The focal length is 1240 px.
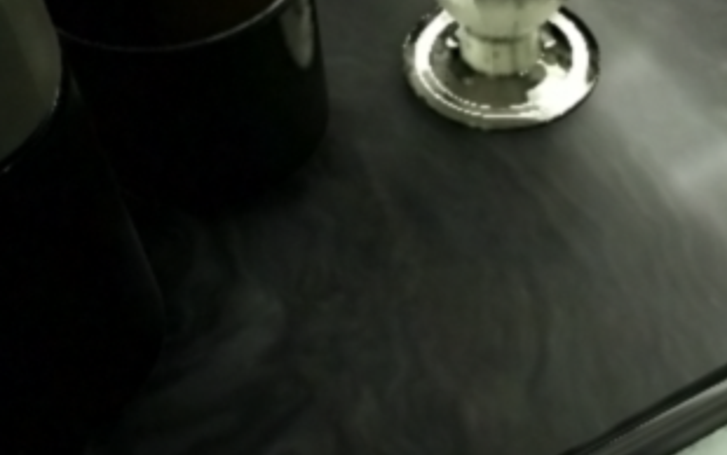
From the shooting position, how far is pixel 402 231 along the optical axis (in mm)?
485

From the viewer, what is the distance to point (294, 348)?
0.46 metres

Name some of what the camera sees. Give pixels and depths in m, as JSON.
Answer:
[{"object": "dark jar", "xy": [5, 209], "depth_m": 0.356}]

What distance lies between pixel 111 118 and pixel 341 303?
10.7 cm

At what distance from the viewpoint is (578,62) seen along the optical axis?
1.739 feet

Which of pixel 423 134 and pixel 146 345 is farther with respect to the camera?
pixel 423 134

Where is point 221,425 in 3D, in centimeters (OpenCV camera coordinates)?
(-4.9, 6.9, 43.7)

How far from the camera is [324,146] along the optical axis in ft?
1.70

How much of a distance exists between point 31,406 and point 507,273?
0.17 meters

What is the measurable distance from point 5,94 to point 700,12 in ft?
1.08

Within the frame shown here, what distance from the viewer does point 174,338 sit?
46.3 centimetres

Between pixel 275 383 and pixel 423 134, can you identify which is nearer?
pixel 275 383

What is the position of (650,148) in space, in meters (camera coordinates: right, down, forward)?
(0.117, -0.032, 0.501)

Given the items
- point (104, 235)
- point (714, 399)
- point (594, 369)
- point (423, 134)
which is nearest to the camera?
point (714, 399)

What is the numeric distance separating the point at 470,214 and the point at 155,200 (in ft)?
0.40

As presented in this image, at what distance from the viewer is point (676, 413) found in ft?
0.69

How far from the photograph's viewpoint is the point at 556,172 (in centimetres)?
49.7

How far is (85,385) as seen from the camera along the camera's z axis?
422mm
